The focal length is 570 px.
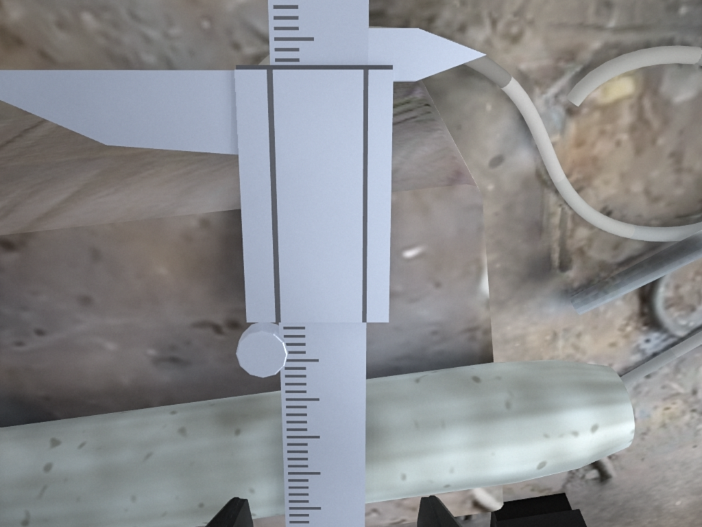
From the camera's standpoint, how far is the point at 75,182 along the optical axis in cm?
14.6

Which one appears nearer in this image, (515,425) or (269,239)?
(269,239)

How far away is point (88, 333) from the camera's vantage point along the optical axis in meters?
0.149

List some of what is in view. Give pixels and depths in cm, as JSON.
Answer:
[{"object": "silver vernier caliper", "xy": [332, 74], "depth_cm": 11.6}]

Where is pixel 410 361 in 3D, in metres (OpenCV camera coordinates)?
(0.017, 0.029, 0.168)

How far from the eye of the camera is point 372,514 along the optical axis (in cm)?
21.9

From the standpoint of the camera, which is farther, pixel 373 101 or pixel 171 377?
pixel 171 377

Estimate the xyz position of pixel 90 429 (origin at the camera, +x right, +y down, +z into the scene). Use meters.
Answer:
(-0.070, 0.044, 0.154)

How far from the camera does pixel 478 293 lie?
154mm

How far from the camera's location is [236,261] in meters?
0.139

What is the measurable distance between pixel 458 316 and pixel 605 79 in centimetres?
9.6

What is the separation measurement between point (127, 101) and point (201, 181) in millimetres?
28

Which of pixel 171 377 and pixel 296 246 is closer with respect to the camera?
pixel 296 246

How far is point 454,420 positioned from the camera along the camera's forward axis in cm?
14.8

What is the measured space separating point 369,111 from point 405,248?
3.8 centimetres

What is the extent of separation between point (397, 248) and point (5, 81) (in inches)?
3.62

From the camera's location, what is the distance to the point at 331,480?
0.465 ft

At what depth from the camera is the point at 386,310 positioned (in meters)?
0.129
